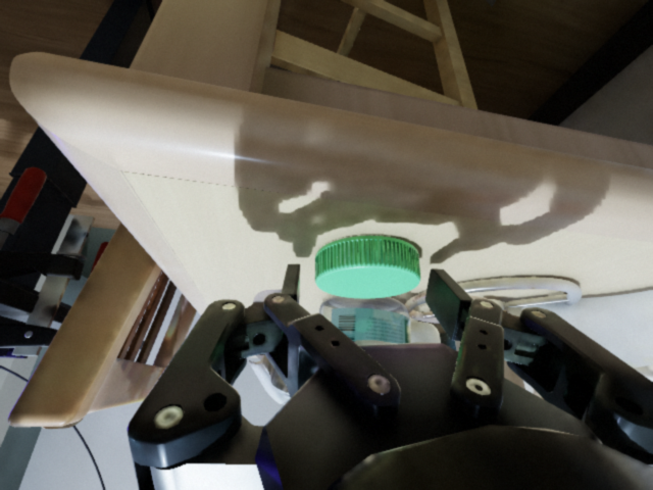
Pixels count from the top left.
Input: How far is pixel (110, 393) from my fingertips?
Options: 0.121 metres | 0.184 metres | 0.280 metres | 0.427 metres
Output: 0.427 metres
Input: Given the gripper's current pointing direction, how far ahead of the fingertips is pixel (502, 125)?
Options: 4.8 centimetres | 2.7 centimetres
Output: 4.8 centimetres
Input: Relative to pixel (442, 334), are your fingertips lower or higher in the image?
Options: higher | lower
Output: higher
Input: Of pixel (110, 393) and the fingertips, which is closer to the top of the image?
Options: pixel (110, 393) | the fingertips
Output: the fingertips
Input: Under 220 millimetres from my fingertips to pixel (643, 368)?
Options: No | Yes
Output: No
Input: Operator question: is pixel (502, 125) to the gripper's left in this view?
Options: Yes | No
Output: No
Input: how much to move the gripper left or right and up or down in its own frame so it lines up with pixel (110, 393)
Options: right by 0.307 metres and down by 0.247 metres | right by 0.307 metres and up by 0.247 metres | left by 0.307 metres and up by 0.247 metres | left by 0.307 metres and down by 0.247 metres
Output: left by 0.307 metres and down by 0.247 metres
